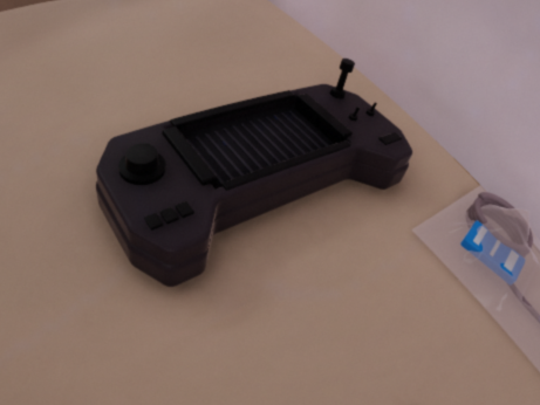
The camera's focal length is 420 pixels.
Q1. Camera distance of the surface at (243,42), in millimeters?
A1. 439 millimeters

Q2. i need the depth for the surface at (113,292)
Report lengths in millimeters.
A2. 212 millimeters

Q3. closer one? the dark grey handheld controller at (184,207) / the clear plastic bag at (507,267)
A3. the dark grey handheld controller

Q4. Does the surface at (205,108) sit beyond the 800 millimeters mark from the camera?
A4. no

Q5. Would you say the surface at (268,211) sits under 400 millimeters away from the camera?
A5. yes

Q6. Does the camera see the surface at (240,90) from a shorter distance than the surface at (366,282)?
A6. no

